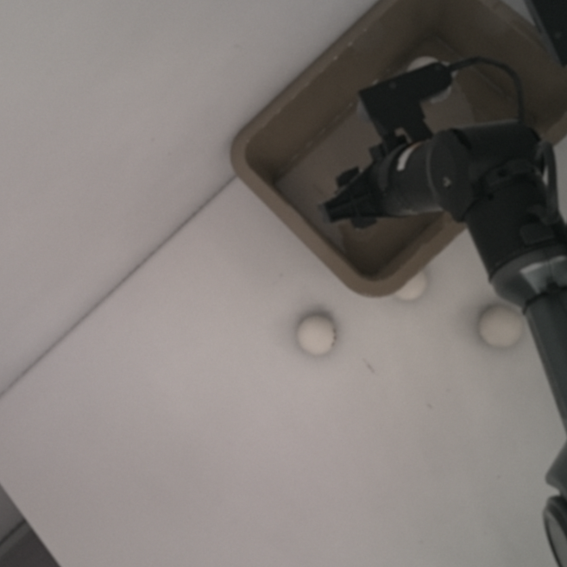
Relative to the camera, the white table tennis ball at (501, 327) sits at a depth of 0.756 meters.
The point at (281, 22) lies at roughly 0.646 meters from the camera.
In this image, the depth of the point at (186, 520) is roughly 0.789 meters.
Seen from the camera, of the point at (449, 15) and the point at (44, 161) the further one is the point at (449, 15).
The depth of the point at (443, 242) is 0.721 meters.
